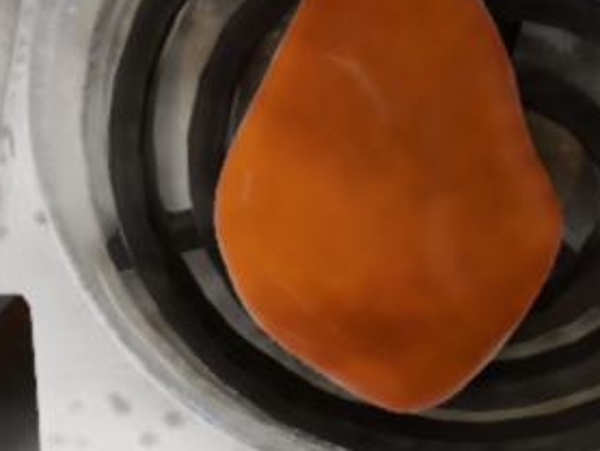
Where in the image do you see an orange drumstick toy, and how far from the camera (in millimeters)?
(333, 188), 109 millimeters

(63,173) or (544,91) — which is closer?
(544,91)

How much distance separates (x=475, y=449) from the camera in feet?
0.508

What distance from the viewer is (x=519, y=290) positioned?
121 millimetres

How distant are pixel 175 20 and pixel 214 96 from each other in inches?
0.46

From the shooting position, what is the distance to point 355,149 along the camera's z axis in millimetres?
108

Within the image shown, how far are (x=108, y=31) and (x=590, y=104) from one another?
7.0 centimetres

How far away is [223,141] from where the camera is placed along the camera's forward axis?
0.445 ft

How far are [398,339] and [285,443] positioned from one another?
57mm

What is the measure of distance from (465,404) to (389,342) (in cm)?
4.1

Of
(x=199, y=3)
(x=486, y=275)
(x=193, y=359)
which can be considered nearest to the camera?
(x=486, y=275)

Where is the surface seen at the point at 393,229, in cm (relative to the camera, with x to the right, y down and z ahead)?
(1.1, 0.0, 11.1)

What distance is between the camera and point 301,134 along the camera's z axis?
10.8 cm

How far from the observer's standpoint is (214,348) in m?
0.151

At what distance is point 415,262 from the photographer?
0.371ft

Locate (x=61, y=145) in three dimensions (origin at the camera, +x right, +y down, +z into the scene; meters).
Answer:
(-0.036, -0.012, 0.145)

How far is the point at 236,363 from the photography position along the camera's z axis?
152mm
